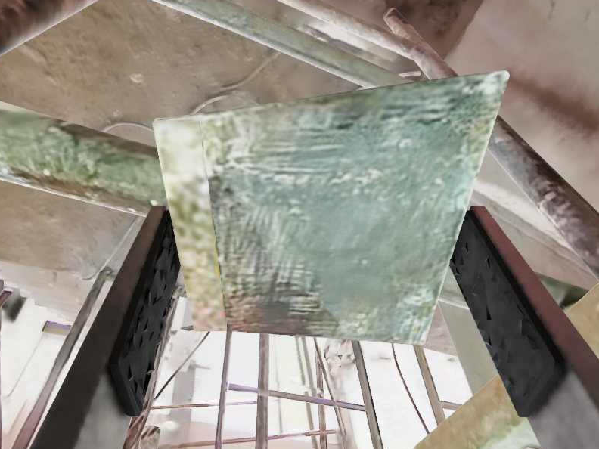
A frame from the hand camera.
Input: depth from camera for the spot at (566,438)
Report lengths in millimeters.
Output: 89 millimeters
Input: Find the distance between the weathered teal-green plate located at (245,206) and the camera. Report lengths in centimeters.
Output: 12.2 centimeters
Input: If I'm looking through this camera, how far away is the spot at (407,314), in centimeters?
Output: 15.4 centimeters
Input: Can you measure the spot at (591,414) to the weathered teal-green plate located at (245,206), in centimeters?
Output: 8.9 centimeters
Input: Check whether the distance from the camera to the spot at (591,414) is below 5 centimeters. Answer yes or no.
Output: no
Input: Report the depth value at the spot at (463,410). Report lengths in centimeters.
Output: 35.6 centimeters
